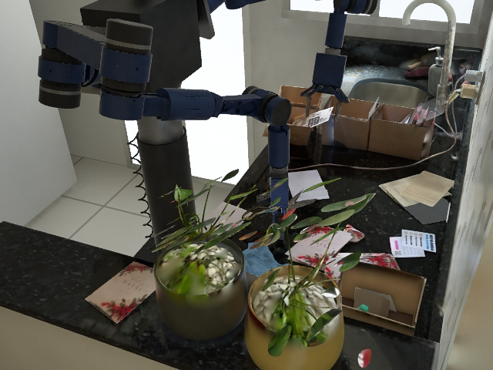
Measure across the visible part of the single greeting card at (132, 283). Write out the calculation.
Real span ≈ 14.6 cm
Opposite edges: (101, 311), (151, 267)
Span in the image = sqrt((151 - 101)^2 + (311 - 267)^2) = 67 px
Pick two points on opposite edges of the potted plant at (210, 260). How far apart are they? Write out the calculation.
Real span ≈ 16.9 cm
Opposite edges: (156, 257), (244, 263)
Span in the image = sqrt((244 - 156)^2 + (263 - 257)^2) = 88 px
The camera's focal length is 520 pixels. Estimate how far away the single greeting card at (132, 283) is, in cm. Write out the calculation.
Depth = focal length * real span / span in the image = 520 * 14.6 / 67 = 113.3 cm
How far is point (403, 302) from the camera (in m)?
1.100
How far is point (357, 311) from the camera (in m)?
0.989
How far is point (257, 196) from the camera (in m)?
1.237
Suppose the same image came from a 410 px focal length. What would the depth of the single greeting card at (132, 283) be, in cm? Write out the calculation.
Depth = focal length * real span / span in the image = 410 * 14.6 / 67 = 89.3 cm
